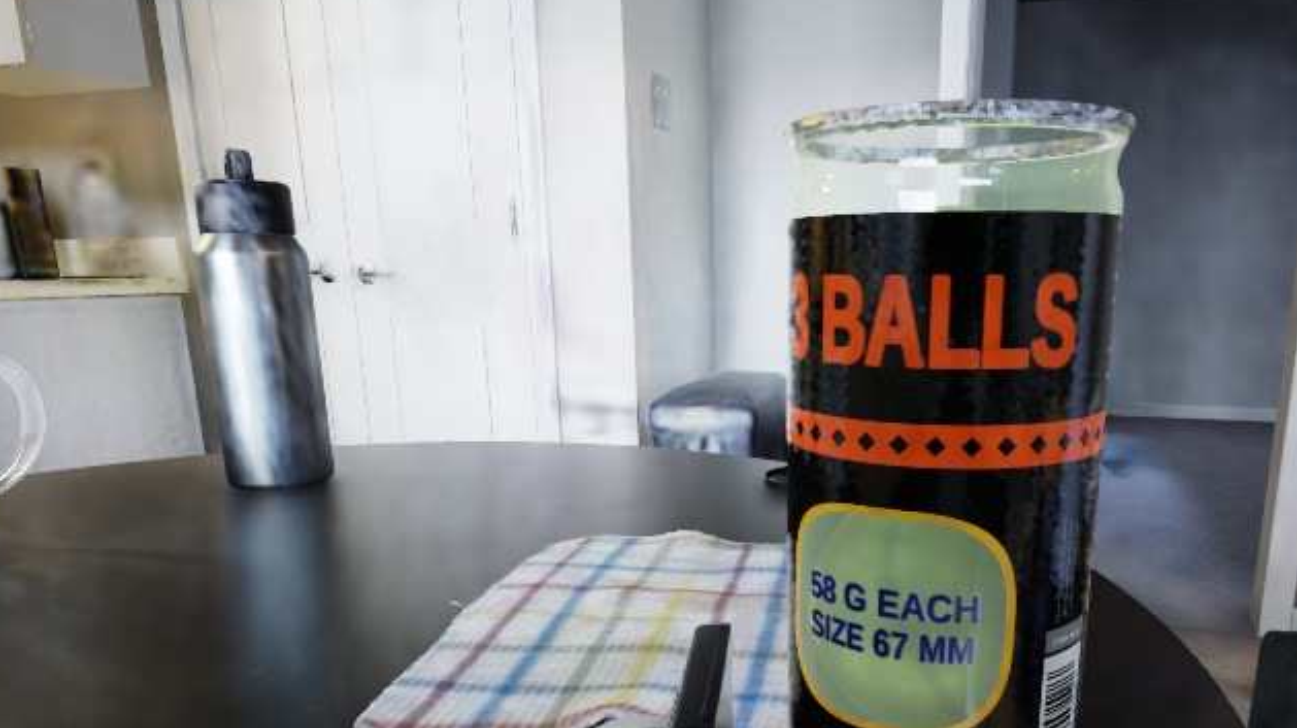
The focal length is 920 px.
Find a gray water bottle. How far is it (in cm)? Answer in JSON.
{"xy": [271, 399], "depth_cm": 77.3}
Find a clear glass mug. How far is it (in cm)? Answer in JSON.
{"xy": [13, 372], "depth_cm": 62.3}
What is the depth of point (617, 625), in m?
0.48
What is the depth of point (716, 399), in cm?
197.1
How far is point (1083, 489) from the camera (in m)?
0.20
